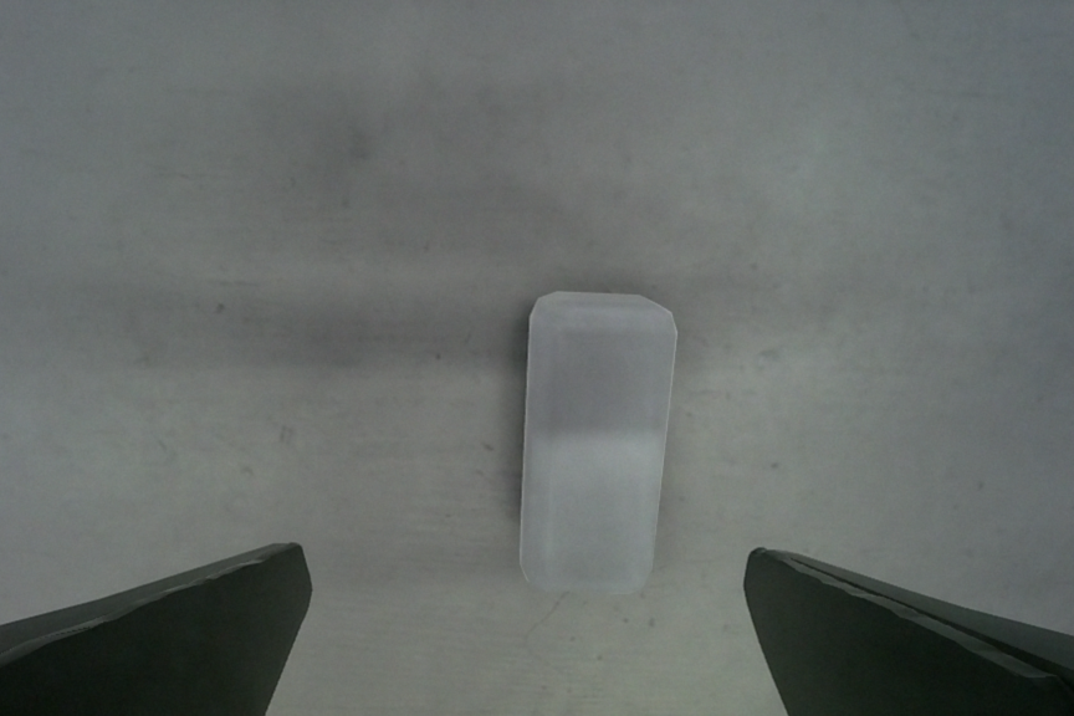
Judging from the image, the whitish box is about 8.6 centimeters long.
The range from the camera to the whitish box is 14.9 centimeters.
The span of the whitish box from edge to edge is 3.9 centimeters.
